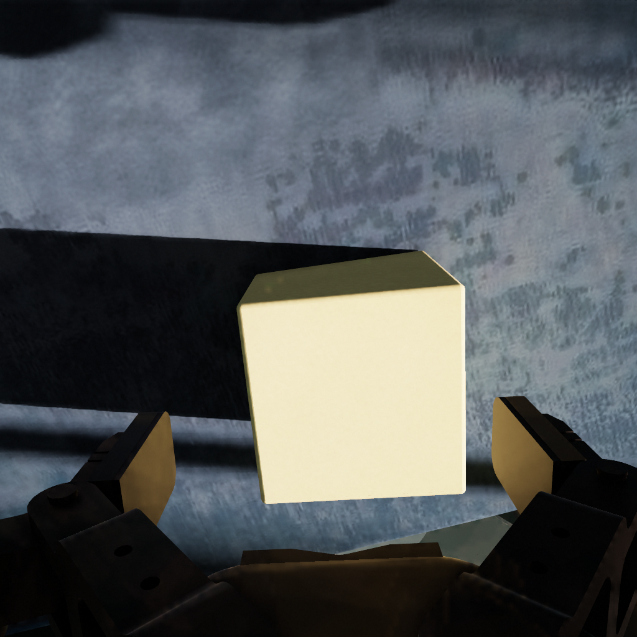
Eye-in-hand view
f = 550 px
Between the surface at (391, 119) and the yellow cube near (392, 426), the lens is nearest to the yellow cube near (392, 426).
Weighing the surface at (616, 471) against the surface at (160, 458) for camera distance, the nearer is the surface at (616, 471).
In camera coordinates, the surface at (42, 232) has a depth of 23.5 centimetres.
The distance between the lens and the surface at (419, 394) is 17.8 centimetres.
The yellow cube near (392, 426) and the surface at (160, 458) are 7.7 centimetres apart.
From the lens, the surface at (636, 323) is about 24.4 centimetres away.
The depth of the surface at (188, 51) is 21.8 centimetres.
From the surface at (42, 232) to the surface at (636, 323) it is 26.2 centimetres.
